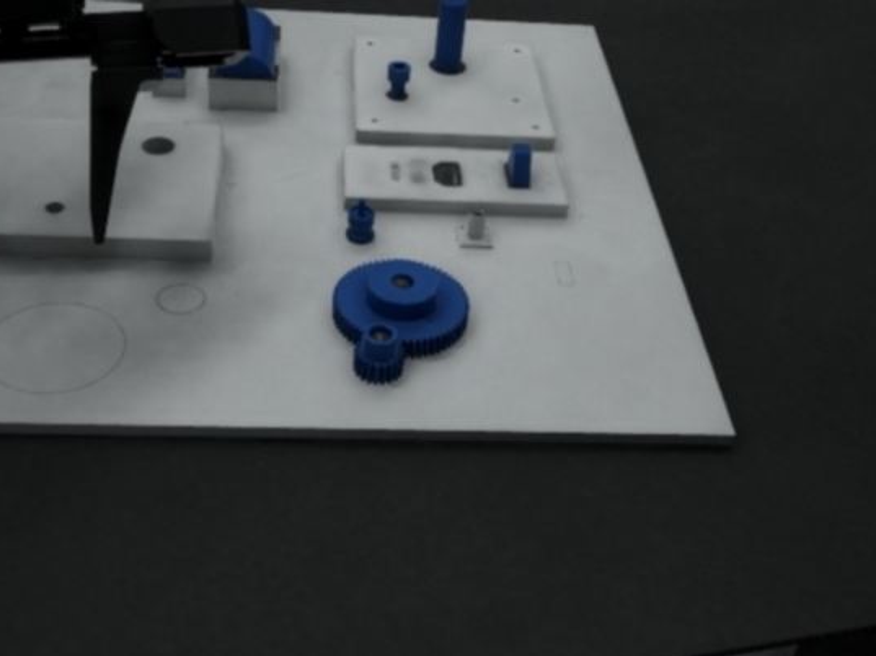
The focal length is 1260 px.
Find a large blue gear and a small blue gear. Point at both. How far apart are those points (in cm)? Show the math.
Large blue gear: at (421, 330), depth ≈ 56.4 cm
Small blue gear: at (389, 367), depth ≈ 54.5 cm
Offset across the image ≈ 2.2 cm
Depth offset = 56.4 - 54.5 = 1.9 cm
Straight-line distance = √(offset across the image² + depth offset²) = √(2.2² + 1.9²) = 2.9 cm
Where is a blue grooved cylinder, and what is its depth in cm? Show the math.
Location: (362, 234)
Opposite edges: (360, 199), (360, 244)
Size in the image = 244 - 199 = 45 px
Actual size ≈ 2.3 cm
Distance = focal length × actual size / size in the image = 1260 × 2.3 / 45 = 64.4 cm
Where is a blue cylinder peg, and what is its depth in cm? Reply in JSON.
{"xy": [449, 31], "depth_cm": 72.9}
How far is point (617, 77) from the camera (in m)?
0.79
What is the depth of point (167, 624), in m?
0.46
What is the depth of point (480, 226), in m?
0.63
